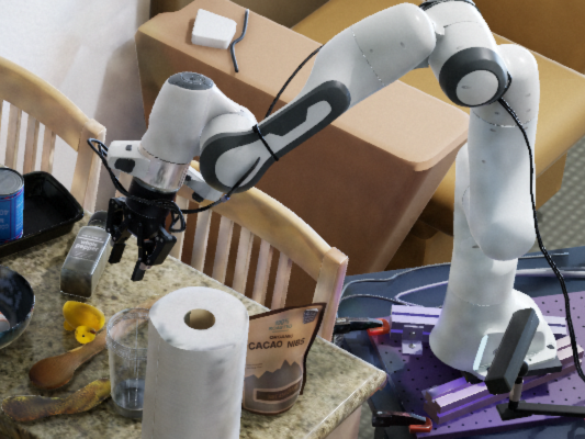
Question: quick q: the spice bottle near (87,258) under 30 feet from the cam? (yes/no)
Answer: Yes

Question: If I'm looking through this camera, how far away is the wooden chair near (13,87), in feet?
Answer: About 15.2 feet from the camera.

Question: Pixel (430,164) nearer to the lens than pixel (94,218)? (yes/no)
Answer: No

